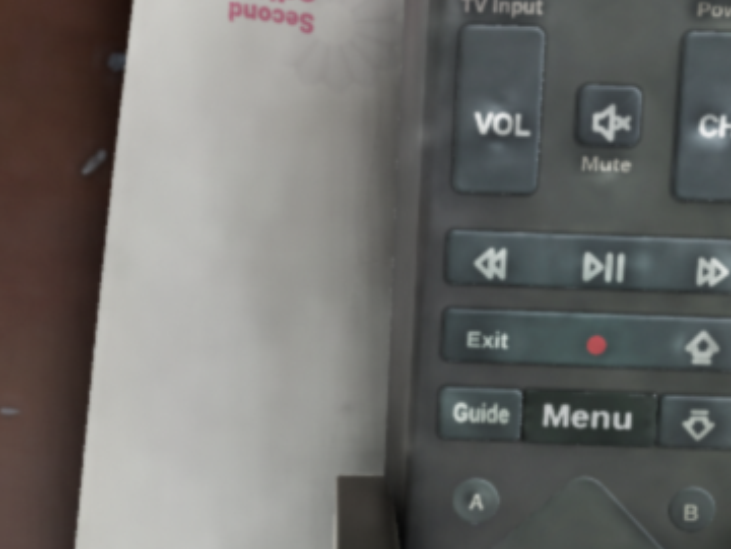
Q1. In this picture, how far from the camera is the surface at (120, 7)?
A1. 169 mm.

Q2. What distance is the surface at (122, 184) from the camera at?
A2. 166 mm.

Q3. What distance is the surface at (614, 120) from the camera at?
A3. 143 mm.

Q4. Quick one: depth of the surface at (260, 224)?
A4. 169 mm.

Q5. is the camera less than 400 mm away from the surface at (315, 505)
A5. Yes.

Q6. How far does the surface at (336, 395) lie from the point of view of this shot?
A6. 175 mm.

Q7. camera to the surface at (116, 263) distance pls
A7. 169 mm.

